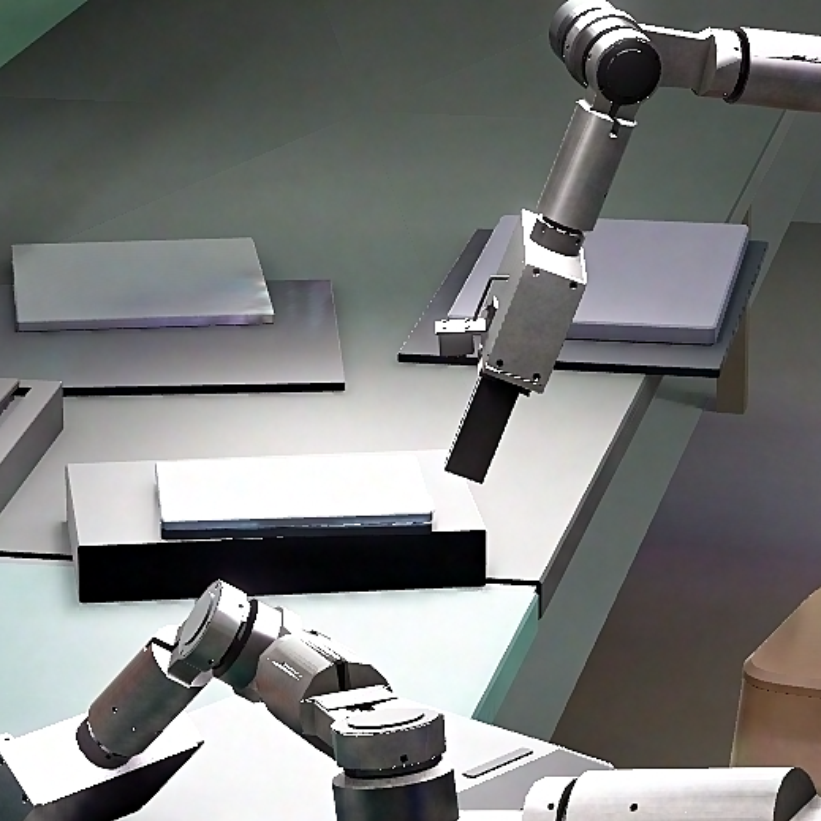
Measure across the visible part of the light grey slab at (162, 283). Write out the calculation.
Physical span ≈ 22.8 cm
Edge pixels: (14, 288), (264, 280)
Apparent span = √((264 − 14)² + (288 − 280)²) = 250 px
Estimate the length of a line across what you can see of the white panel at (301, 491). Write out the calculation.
Physical span ≈ 20.1 cm
Edge pixels: (158, 496), (425, 488)
Apparent span = √((425 − 158)² + (496 − 488)²) = 267 px
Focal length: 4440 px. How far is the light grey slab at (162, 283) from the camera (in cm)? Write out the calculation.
Distance from the camera = focal length × physical span / apparent span = 4440 × 22.8 / 250 = 404.9 cm
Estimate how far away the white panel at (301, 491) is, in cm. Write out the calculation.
Distance from the camera = focal length × physical span / apparent span = 4440 × 20.1 / 267 = 334.2 cm
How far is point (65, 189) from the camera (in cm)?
447.8
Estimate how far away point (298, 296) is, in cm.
406.5
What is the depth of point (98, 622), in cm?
325.3
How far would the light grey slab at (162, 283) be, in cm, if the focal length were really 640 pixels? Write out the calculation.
Distance from the camera = focal length × physical span / apparent span = 640 × 22.8 / 250 = 58.4 cm
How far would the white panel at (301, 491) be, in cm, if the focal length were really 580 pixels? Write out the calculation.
Distance from the camera = focal length × physical span / apparent span = 580 × 20.1 / 267 = 43.7 cm
